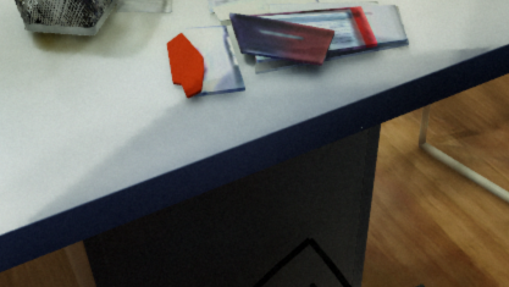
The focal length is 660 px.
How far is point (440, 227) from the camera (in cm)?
130.5
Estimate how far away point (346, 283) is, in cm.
73.2
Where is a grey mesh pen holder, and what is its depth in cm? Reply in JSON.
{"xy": [99, 15], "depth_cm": 57.3}
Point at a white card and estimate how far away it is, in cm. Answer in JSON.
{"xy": [211, 47], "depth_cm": 53.8}
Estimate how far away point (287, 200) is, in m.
0.768
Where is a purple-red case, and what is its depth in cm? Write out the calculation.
Location: (305, 47)
Edges: (234, 32), (329, 48)
Apparent size = √((329 - 234)² + (48 - 32)²) = 96 px
True size ≈ 7.7 cm
Depth = focal length · true size / apparent size = 660 · 7.7 / 96 = 52.9 cm
